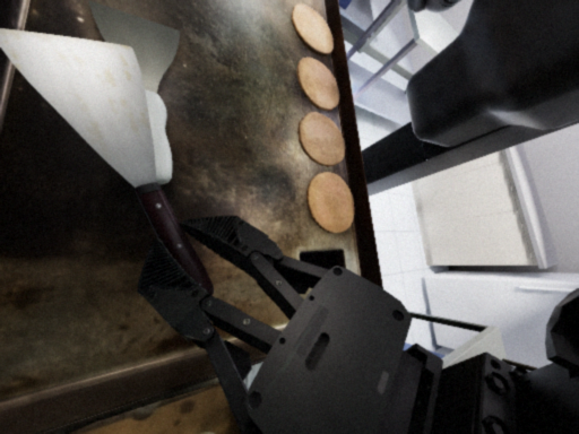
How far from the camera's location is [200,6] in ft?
1.136

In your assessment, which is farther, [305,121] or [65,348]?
[305,121]

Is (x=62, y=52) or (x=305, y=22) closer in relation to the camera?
(x=62, y=52)

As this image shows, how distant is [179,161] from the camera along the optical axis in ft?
0.919

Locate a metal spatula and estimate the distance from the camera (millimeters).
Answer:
(83, 83), 167 millimeters

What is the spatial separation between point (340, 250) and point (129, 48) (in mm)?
390

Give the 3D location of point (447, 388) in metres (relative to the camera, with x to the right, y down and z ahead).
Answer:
(0.060, 0.065, 0.078)

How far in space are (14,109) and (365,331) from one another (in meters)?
0.374

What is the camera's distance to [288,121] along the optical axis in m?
0.392

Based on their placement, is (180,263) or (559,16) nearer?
(180,263)

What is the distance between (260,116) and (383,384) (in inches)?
14.91

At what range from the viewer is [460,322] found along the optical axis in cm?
114.1

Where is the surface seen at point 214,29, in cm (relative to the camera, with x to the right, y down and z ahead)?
(-12.7, -31.6, 35.0)

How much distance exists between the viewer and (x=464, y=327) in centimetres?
112.7

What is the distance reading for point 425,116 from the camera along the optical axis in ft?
1.543

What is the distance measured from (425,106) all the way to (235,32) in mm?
425

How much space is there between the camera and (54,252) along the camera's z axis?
205 mm

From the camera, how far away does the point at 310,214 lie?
14.54 inches
